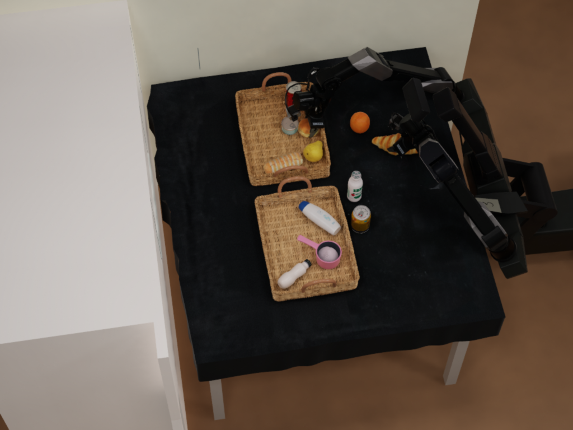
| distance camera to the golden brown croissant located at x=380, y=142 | 13.0ft |
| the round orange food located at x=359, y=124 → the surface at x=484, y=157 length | 1.5ft |
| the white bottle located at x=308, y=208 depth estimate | 12.4ft |
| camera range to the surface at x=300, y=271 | 12.0ft |
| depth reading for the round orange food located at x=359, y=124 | 13.0ft |
